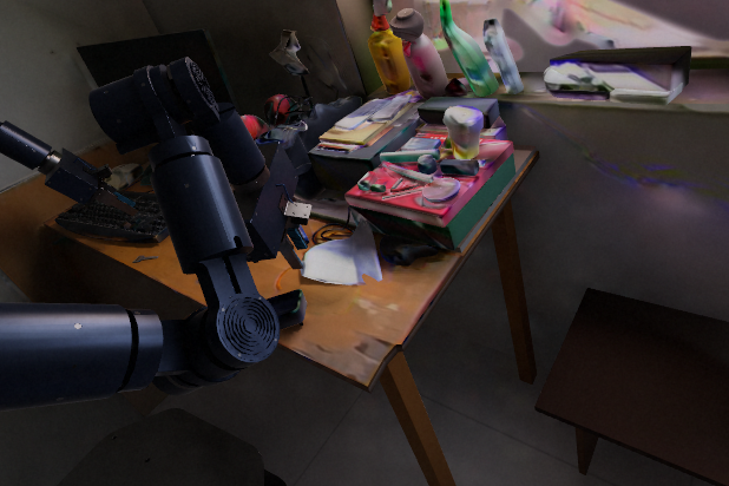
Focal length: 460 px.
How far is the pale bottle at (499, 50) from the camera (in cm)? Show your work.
Actual size ~ 15.5 cm
Endpoints: (487, 18), (515, 94)
Apparent size = sqrt((515 - 487)**2 + (94 - 18)**2) = 81 px
Depth = focal length * actual size / apparent size = 460 * 15.5 / 81 = 88.0 cm
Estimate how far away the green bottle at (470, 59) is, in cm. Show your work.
Actual size ~ 21.0 cm
Endpoints: (439, 0), (489, 95)
Apparent size = sqrt((489 - 439)**2 + (95 - 0)**2) = 107 px
Depth = focal length * actual size / apparent size = 460 * 21.0 / 107 = 90.3 cm
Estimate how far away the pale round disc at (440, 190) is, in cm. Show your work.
Actual size ~ 6.4 cm
Endpoints: (425, 198), (459, 181)
Apparent size = sqrt((459 - 425)**2 + (198 - 181)**2) = 38 px
Depth = focal length * actual size / apparent size = 460 * 6.4 / 38 = 77.5 cm
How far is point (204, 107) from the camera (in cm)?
51.2
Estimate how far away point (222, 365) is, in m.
0.459
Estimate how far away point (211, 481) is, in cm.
94.1
